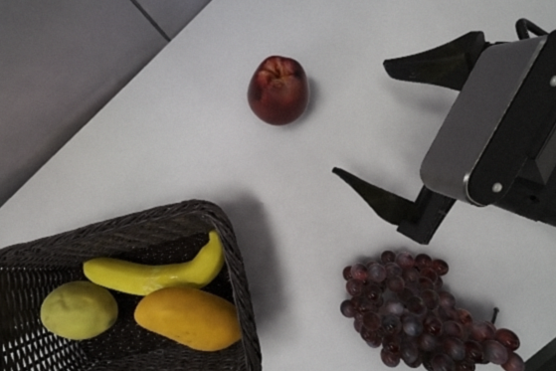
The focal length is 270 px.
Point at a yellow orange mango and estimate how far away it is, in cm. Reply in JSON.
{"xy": [188, 319], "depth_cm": 28.1}
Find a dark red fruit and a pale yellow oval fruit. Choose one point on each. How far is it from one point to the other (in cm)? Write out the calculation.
Dark red fruit: at (270, 100), depth ≈ 28.3 cm
Pale yellow oval fruit: at (61, 312), depth ≈ 30.3 cm
Offset in the image plane ≈ 32.4 cm
Depth offset = 30.3 - 28.3 = 2.0 cm
Distance = √(offset in the image plane² + depth offset²) = √(32.4² + 2.0²) = 32.5 cm
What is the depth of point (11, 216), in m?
0.39
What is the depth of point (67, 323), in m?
0.30
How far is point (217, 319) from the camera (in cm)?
29.1
